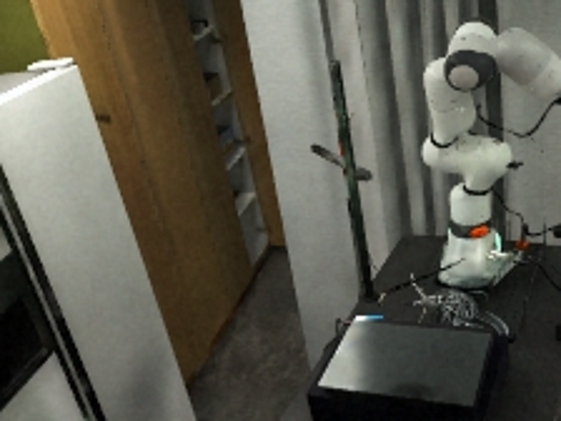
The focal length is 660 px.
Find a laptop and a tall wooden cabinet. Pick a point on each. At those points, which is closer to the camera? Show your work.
Laptop: at (422, 372), depth ~ 143.8 cm
Tall wooden cabinet: at (194, 136), depth ~ 318.8 cm
Compare the depths: 143.8 < 318.8
Closer to the camera: laptop
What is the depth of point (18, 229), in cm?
189.9
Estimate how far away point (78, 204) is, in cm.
216.7
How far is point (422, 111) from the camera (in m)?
2.504
